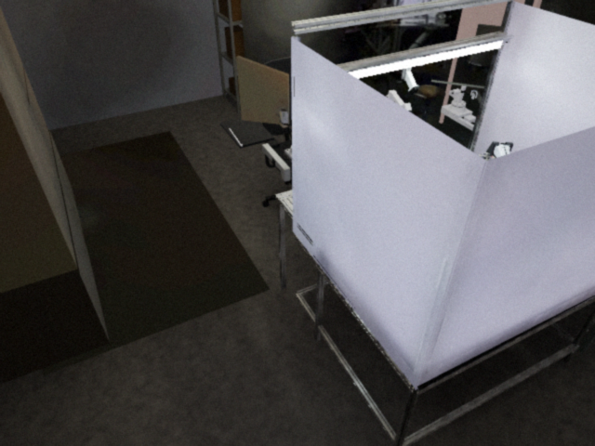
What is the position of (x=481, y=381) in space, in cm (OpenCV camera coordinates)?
(102.1, 88.1, 252.4)

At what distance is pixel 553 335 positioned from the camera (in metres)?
2.760

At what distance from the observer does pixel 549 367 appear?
8.505 ft

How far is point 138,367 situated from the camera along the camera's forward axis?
8.501 ft

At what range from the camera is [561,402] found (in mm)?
2427

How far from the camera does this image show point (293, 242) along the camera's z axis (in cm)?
341.8

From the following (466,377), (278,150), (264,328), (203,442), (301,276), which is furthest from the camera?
(278,150)

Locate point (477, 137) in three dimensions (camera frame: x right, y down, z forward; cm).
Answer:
(108.9, -51.5, 275.0)

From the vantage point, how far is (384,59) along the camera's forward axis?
2.094 m

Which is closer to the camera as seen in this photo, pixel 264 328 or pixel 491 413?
pixel 491 413

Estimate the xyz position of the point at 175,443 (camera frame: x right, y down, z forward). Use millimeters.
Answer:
(-608, 1099, 2260)

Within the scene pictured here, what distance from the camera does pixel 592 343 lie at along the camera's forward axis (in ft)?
8.921

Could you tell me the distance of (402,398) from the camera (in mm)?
2447

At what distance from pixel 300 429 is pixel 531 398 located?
1256mm

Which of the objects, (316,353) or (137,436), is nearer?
(137,436)

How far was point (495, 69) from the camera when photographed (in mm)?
2486

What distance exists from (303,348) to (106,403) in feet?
3.640

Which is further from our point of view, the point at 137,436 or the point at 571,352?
the point at 571,352

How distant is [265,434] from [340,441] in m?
0.380

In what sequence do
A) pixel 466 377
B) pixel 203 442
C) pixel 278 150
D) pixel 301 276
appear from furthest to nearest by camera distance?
pixel 278 150 > pixel 301 276 > pixel 466 377 > pixel 203 442

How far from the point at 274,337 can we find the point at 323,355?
0.313 m

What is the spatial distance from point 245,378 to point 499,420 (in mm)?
1357

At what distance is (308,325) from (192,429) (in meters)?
0.887
